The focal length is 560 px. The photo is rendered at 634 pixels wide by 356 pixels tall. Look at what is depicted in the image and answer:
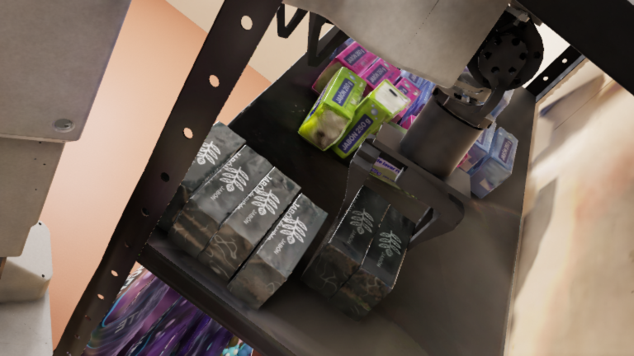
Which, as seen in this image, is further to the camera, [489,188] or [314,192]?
[489,188]

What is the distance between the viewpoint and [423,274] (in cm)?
66.9

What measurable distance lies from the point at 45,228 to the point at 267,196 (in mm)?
1470

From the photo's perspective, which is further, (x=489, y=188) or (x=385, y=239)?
(x=489, y=188)

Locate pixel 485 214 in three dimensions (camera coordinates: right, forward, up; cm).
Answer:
(24.7, 82.2, -5.4)

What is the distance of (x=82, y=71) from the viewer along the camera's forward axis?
2.541 feet

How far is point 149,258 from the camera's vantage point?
0.510 meters

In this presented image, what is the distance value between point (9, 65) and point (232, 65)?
0.511 metres

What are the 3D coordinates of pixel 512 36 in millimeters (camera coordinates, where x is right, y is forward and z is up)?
(156, 448, 113)

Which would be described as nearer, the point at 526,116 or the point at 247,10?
the point at 247,10

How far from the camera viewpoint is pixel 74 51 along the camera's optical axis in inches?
29.29

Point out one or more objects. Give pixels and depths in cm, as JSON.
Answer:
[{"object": "green laundry soap", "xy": [319, 125], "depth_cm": 69.4}, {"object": "black soap bar", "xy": [274, 272], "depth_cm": 47.9}]

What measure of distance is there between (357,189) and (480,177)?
348mm

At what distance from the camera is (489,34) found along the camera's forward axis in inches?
18.19

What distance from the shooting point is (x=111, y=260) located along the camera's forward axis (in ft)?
1.741

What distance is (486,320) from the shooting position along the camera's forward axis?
2.219 feet

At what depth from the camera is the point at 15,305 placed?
5.490 feet

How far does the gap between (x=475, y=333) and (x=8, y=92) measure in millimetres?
682
